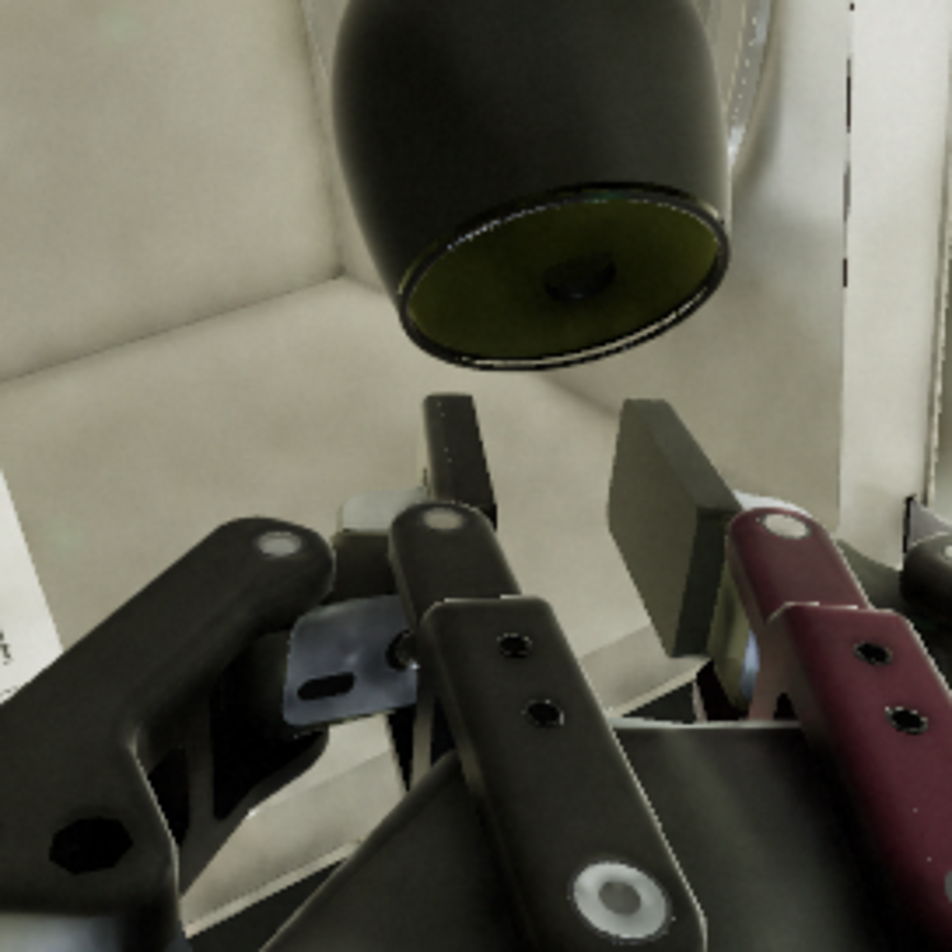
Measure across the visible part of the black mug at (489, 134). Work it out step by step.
Physical size ≈ 9.6 cm
Edge pixels: (339, 165), (720, 88)
Apparent size = √((720 - 339)² + (165 - 88)²) = 389 px
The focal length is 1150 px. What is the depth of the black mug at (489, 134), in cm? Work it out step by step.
Depth = focal length · physical size / apparent size = 1150 · 9.6 / 389 = 28.4 cm
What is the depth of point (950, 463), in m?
0.365
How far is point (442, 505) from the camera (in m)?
0.131
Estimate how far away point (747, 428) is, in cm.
36.5
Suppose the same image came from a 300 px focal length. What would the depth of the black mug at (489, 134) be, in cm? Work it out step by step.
Depth = focal length · physical size / apparent size = 300 · 9.6 / 389 = 7.4 cm
